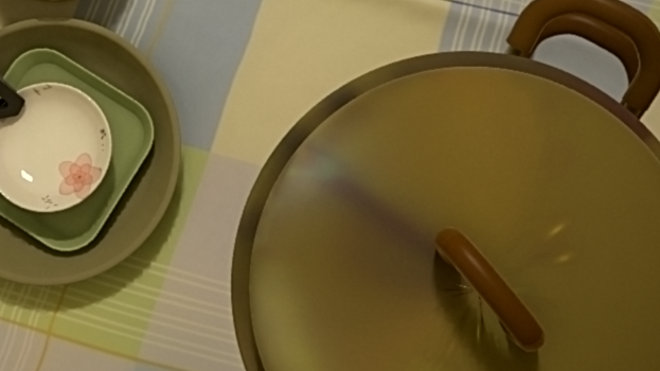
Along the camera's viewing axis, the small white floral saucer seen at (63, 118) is 92.4 centimeters out.
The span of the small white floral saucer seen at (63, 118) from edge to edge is 10.0 centimeters.
